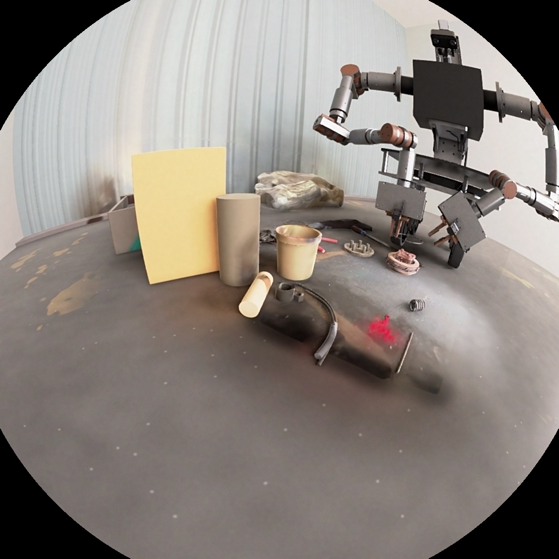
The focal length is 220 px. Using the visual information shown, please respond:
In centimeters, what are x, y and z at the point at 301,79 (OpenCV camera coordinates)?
(18.8, -174.7, 133.2)

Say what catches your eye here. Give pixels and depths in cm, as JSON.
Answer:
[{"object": "small metal ring", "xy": [286, 289], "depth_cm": 45.4}, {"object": "crumpled sack", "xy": [271, 193], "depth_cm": 121.1}, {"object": "grey-brown cylinder", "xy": [239, 218], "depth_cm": 40.2}, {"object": "curved cable", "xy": [319, 356], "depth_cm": 30.3}, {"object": "dark brown rag", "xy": [331, 225], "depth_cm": 93.5}, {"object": "small cream cylinder", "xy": [260, 284], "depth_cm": 42.0}]

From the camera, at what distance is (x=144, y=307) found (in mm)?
384

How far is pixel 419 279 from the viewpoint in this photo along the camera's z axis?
0.562 m

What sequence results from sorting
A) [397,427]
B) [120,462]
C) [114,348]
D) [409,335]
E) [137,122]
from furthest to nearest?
[137,122]
[409,335]
[114,348]
[397,427]
[120,462]

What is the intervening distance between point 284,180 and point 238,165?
16.27 inches

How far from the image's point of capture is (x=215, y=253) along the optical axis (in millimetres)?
507

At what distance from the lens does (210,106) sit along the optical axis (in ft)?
3.896

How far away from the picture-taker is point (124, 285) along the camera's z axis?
0.444m

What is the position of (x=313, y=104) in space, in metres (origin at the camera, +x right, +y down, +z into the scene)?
(0.302, -1.575, 1.508)

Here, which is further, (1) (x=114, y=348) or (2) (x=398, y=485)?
(1) (x=114, y=348)

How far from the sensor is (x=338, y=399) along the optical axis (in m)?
0.246

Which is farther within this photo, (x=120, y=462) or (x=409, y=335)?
(x=409, y=335)

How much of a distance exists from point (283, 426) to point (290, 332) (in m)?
0.166

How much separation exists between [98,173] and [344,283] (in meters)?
1.679

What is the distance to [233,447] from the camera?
18.4cm

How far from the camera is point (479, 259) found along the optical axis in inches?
32.45

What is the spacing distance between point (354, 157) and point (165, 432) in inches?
98.71
